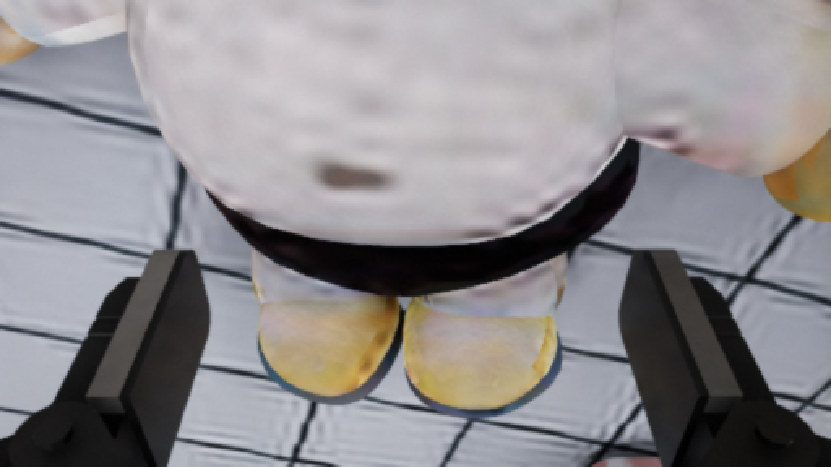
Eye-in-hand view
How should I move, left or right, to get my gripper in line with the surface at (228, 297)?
left
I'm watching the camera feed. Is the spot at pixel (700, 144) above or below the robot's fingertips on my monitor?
above
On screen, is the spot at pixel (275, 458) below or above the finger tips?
below
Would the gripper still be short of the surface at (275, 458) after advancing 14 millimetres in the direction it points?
yes
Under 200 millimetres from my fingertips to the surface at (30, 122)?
yes
